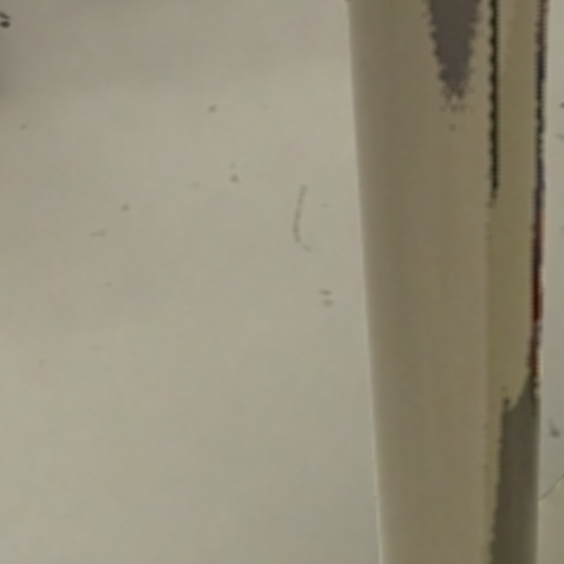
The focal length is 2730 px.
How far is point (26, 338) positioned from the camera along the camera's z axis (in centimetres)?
62.5

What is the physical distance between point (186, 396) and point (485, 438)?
225 millimetres

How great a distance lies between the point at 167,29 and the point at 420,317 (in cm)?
32.3

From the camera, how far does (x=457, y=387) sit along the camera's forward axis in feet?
1.253

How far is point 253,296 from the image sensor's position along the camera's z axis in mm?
629

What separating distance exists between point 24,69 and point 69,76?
0.012 meters

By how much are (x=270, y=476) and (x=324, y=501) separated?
14 millimetres

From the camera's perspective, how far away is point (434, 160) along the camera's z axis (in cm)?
34.5

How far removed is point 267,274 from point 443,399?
0.250 m

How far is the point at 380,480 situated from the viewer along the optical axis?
0.414 metres

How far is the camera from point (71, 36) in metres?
0.684

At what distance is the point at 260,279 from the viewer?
632 millimetres

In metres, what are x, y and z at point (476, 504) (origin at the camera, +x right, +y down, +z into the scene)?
(0.029, 0.033, 0.405)

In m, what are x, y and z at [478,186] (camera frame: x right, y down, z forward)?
(0.025, -0.012, 0.349)

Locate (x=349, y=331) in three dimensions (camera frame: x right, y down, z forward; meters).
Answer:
(0.015, 0.011, 0.621)

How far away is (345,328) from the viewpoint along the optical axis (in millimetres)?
621

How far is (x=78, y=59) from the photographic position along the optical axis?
2.228 ft
